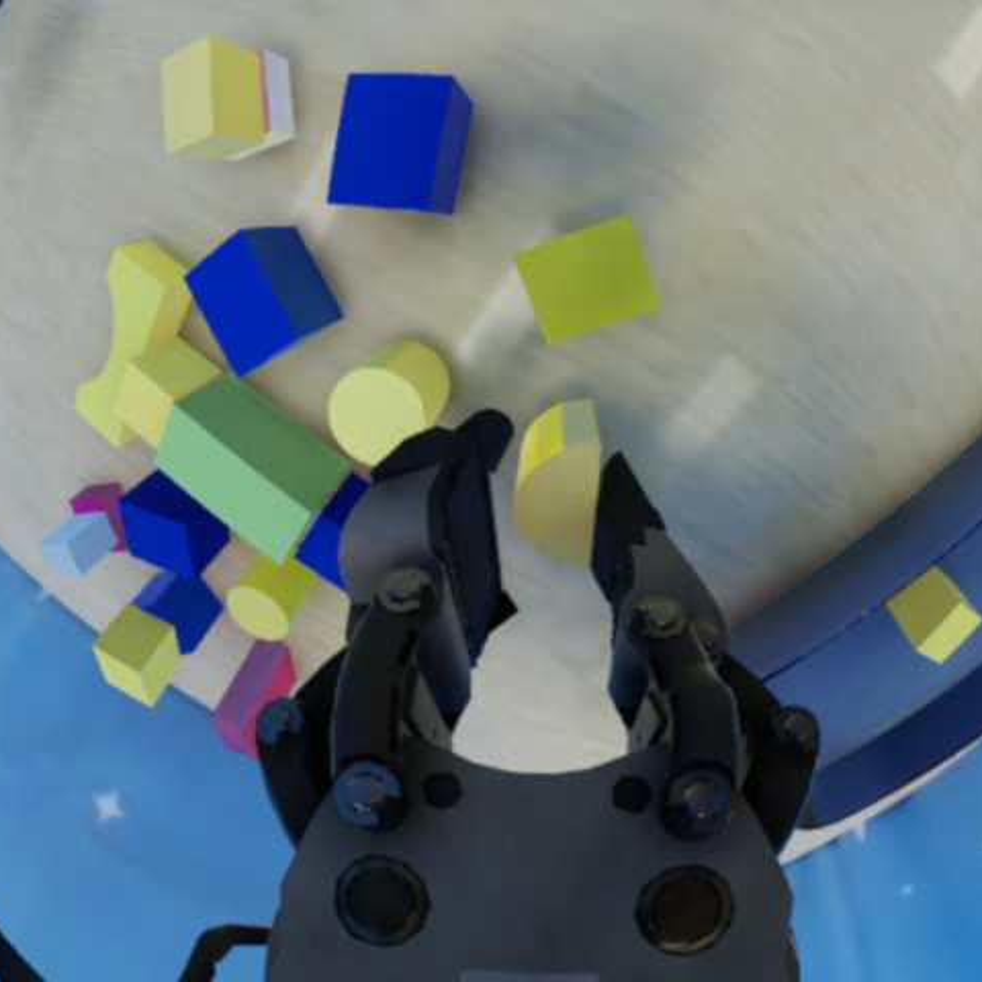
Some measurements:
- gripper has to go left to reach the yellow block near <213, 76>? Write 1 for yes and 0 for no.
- 1
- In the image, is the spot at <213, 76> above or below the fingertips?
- above
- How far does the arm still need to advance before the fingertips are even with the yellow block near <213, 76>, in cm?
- about 2.8 cm
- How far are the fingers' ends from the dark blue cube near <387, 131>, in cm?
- about 9.8 cm
